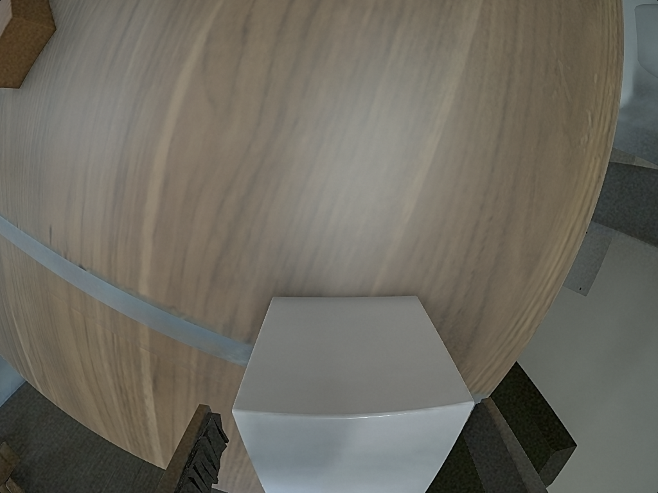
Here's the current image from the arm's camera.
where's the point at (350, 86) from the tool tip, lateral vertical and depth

Getting the fingertips onto the point at (350, 86) requires moving 0.1 cm right, 11.7 cm up and 5.0 cm forward.

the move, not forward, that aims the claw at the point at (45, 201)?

For a straight-on approach to the point at (45, 201), shift the end effector 17.8 cm left and 8.1 cm up.

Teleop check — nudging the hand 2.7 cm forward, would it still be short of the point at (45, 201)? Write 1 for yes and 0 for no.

1

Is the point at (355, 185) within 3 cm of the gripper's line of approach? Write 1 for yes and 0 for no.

0

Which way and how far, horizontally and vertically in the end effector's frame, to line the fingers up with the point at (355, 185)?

The in-plane displacement from the gripper axis to the point at (355, 185) amounts to 0.3 cm right and 7.8 cm up.

